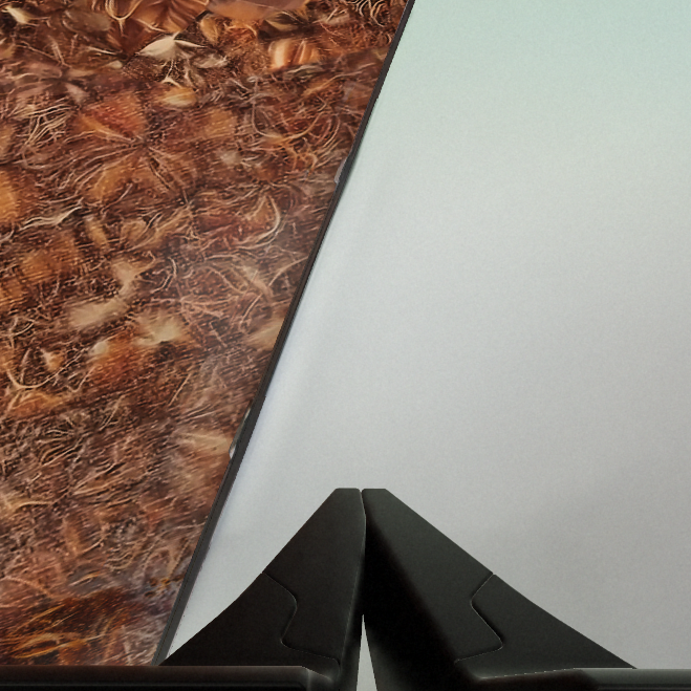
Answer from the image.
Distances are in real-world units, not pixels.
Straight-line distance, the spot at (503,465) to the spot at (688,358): 10.9 cm.
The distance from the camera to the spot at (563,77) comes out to 41.8 cm.
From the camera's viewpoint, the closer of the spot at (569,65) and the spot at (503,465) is the spot at (503,465).
